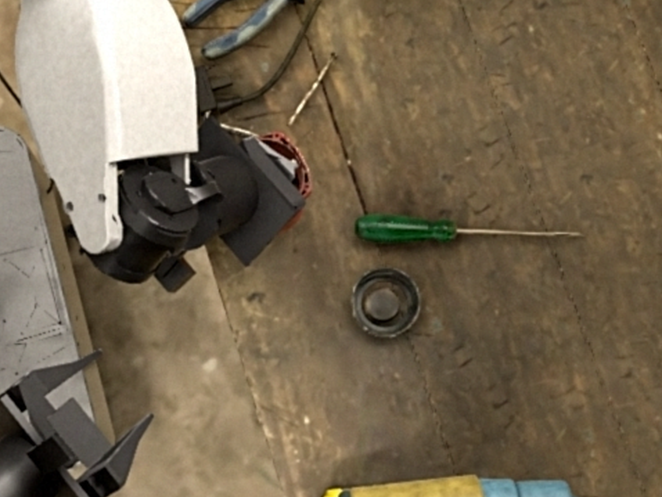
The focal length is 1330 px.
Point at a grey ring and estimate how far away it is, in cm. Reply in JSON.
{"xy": [370, 276], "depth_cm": 120.8}
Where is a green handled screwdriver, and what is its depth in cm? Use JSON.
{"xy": [394, 227], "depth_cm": 120.1}
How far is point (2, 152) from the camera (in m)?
1.90
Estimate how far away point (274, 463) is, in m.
1.17
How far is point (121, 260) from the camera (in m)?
0.91
